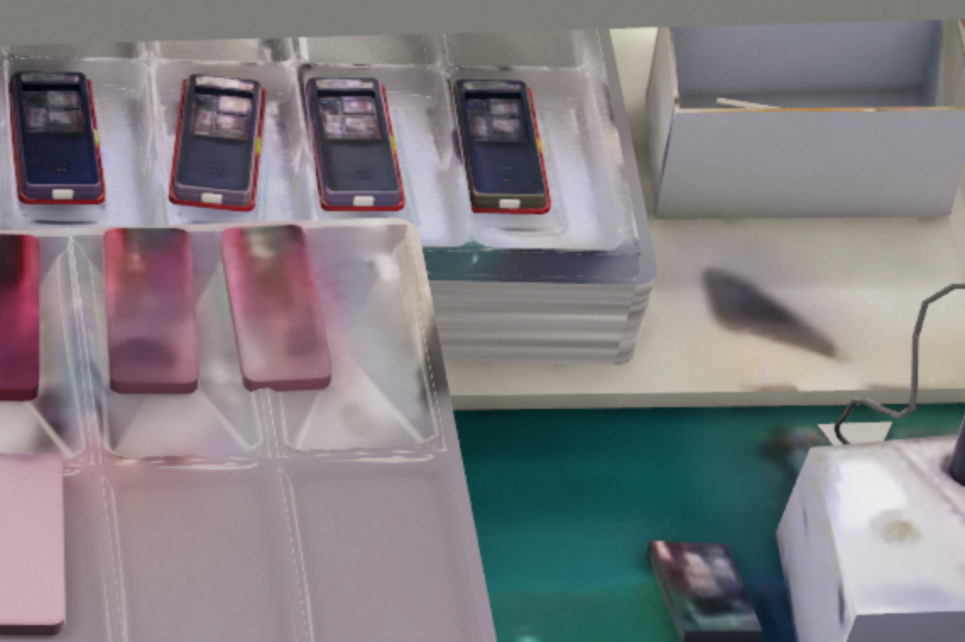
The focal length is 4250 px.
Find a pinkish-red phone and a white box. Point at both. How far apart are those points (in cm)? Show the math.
Pinkish-red phone: pixel (261, 315), depth ≈ 233.3 cm
White box: pixel (911, 570), depth ≈ 235.7 cm
Offset in the image plane ≈ 38.7 cm
Depth offset = 235.7 − 233.3 = 2.4 cm
Distance = √(offset in the image plane² + depth offset²) = √(38.7² + 2.4²) = 38.8 cm
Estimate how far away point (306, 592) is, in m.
2.221
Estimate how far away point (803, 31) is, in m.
2.690
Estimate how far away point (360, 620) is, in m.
2.215
